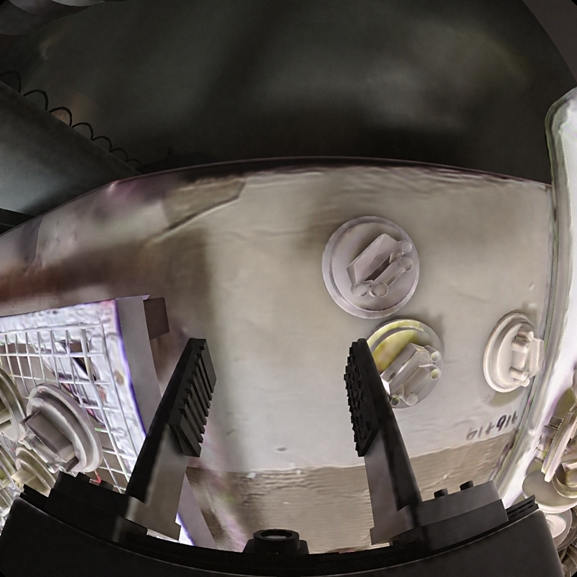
Query: What is the distance between the camera and the white wire tray seen at x=127, y=409, in centimetres? No need to be exact.
Result: 12 cm
Query: Estimate the distance between the camera and the white disc seen at x=507, y=359. Answer in centimetres. No need to be exact.
Result: 17 cm
Query: Give me the range from the camera to the spot at x=18, y=408. Answer in centimetres. No need to be exact.
Result: 12 cm
Query: I want to know how far the spot at x=151, y=432 is from the camera. Answer in centimetres. No need to be exact.
Result: 7 cm
Query: Where along the depth axis is the spot at x=528, y=280, counting from the camera, in centimetres? No need to be exact.
Result: 18 cm
Query: From the camera, how far is the spot at x=410, y=254, in centimetres? No need to be exact.
Result: 17 cm
Query: Need depth of the spot at x=304, y=388 from the camera. Answer in centimetres. No need to be exact.
Result: 18 cm
Query: Depth of the spot at x=532, y=285 from the viewer, in centimetres? No need to be exact.
Result: 18 cm
